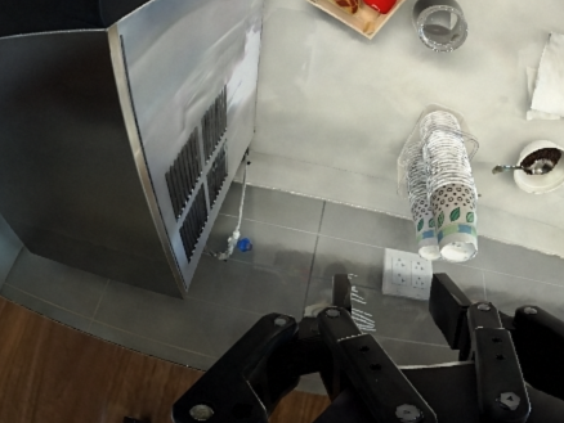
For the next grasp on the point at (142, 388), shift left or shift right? Easy: left.
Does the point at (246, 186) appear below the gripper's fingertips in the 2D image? No.
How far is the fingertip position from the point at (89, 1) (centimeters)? Something like 27.7 cm.
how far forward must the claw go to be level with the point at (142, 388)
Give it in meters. 0.021 m ahead.
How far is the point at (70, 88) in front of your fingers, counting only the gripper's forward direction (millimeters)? Roughly 96 mm ahead of the tips.
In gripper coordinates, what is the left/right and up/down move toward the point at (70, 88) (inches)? Move 10.1 in left and 5.4 in up.
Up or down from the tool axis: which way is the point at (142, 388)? It's down in the gripper's frame.
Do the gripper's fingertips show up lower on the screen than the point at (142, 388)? No.
